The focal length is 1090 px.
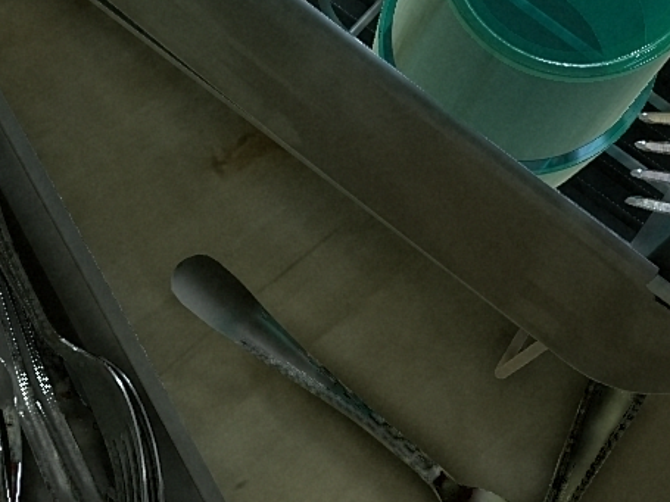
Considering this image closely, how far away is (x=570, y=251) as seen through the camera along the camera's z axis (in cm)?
31.8

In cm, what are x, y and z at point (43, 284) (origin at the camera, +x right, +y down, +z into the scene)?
(-10.5, 1.2, 38.7)

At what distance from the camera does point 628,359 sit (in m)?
0.34

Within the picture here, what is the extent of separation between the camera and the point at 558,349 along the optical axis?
1.183 feet

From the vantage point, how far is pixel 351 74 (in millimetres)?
318

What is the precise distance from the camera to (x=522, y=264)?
1.107ft

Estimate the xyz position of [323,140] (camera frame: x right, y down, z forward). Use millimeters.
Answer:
(-4, -36, 352)

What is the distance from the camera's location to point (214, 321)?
1.310 feet

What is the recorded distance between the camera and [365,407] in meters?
0.39

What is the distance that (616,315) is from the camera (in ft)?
1.08

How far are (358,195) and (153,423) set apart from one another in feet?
0.33

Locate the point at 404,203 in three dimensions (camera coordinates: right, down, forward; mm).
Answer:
(22, -15, 351)

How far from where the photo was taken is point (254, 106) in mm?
363

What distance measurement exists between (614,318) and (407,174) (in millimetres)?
74
